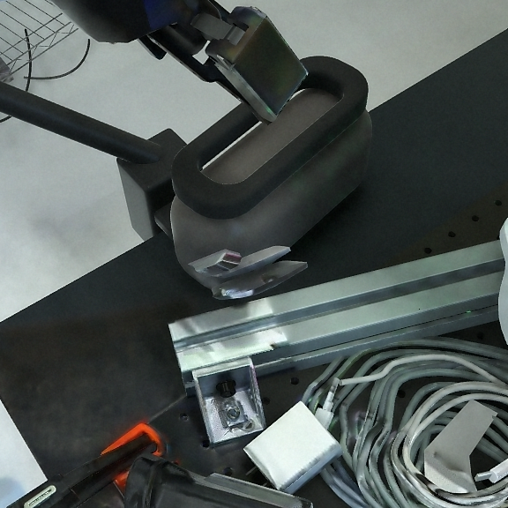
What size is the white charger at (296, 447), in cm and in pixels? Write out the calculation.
True size ≈ 4.8 cm
Opposite edges: (263, 475), (323, 425)
Size in pixels = √((323 - 263)² + (475 - 425)²) = 78 px
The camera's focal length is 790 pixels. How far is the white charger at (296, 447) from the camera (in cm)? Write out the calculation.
Depth = focal length × true size / size in pixels = 790 × 4.8 / 78 = 48.6 cm
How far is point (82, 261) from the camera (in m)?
1.578
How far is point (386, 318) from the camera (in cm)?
52.2
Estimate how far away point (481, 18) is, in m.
1.863
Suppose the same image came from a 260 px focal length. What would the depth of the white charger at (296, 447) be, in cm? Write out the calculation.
Depth = focal length × true size / size in pixels = 260 × 4.8 / 78 = 16.0 cm
